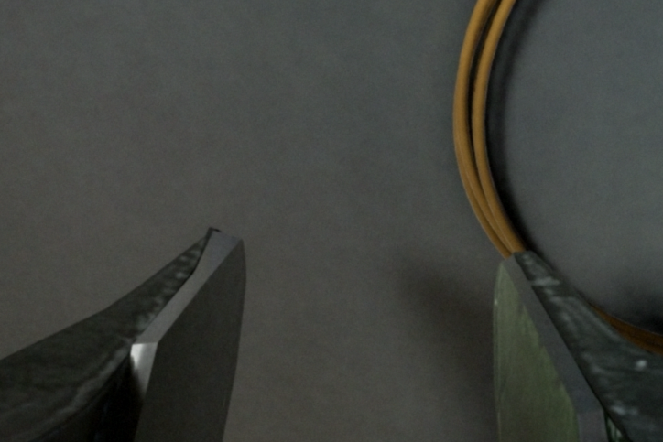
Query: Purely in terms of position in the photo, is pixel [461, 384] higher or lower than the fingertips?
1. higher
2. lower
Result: 2
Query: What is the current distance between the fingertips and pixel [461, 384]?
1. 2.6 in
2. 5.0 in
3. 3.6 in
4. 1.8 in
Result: 3
